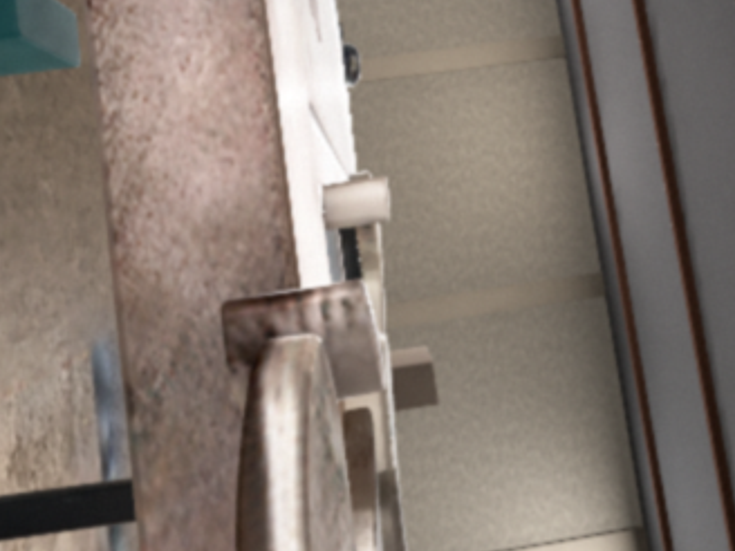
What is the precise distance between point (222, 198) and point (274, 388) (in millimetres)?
77

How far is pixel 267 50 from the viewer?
162 millimetres

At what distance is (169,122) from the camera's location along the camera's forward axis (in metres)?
0.164

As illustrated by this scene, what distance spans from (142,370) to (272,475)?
8.4cm

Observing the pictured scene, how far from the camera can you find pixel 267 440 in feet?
0.330

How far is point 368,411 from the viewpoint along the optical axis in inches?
8.05

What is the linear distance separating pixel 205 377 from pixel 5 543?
74.69 inches

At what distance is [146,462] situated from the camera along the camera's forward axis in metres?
0.173

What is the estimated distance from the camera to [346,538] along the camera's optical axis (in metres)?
0.111

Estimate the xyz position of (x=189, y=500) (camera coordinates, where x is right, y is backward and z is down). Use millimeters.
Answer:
(-44, -174, 52)

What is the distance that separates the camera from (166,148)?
6.49 inches

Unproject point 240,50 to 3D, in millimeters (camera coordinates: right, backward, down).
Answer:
(-34, -162, -61)

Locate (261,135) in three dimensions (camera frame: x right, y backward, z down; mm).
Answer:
(-29, -164, -38)

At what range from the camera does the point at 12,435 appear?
1804 millimetres

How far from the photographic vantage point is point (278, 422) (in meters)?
0.101
